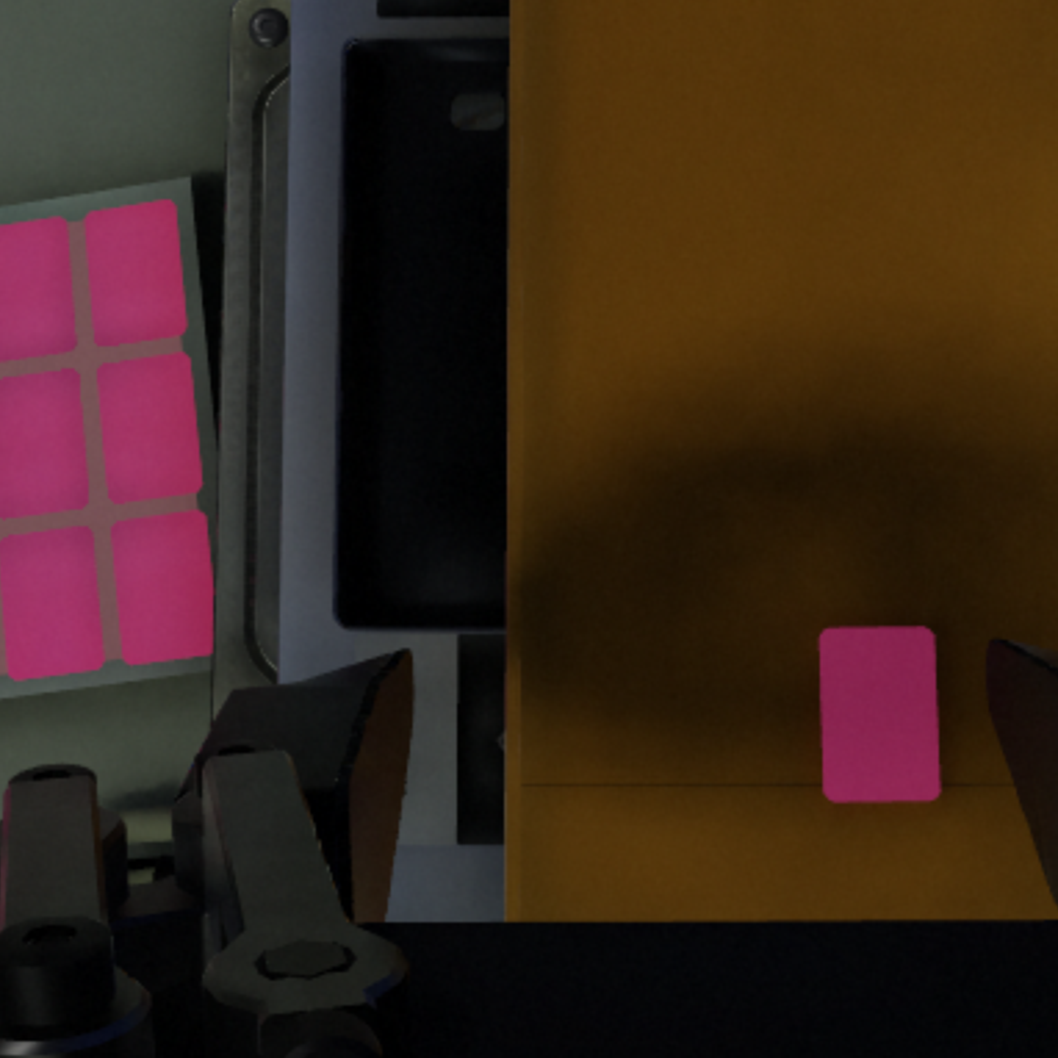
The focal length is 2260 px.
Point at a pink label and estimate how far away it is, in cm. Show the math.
Location: (893, 677)
Edges: (876, 628), (882, 800)
Apparent span = √((882 − 876)² + (800 − 628)²) = 172 px
Actual span ≈ 1.9 cm
Distance from the camera = focal length × actual span ÷ apparent span = 2260 × 1.9 ÷ 172 = 25.0 cm
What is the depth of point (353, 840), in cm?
17.4
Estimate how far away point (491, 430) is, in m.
0.283
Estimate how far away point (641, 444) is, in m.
0.256
